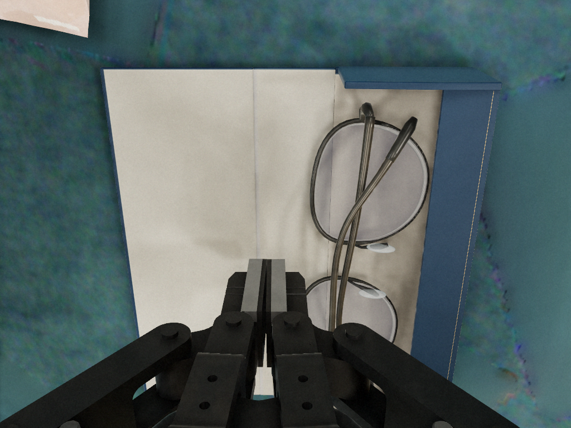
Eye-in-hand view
<question>Range to the eyeglasses at [374, 203], in centimetres?</question>
<answer>It's about 21.1 centimetres away.</answer>
<question>What's the camera-distance offset of the point at [156, 293] beyond the point at [388, 427], in centimetres?</question>
<answer>The point at [156, 293] sits 8.7 centimetres further back.</answer>
<question>Tell me the distance from the viewpoint to the point at [469, 198]. Give it in centimetres.</question>
<answer>Estimated at 18.2 centimetres.</answer>
<question>which of the point at [156, 242] and the point at [294, 285] does the camera see from farther away</question>
<answer>That's the point at [156, 242].</answer>
<question>Is the gap between the camera and the point at [476, 229] smaller than 37 centimetres? Return a boolean.</question>
<answer>true</answer>
<question>Tell me the distance from the viewpoint to the point at [174, 181]. Give it in centimetres.</question>
<answer>Around 20.9 centimetres.</answer>
<question>I'm wondering how far the eyeglasses at [374, 203] is from the point at [469, 198]. Give it in centimetres.</question>
<answer>Estimated: 4.0 centimetres.</answer>
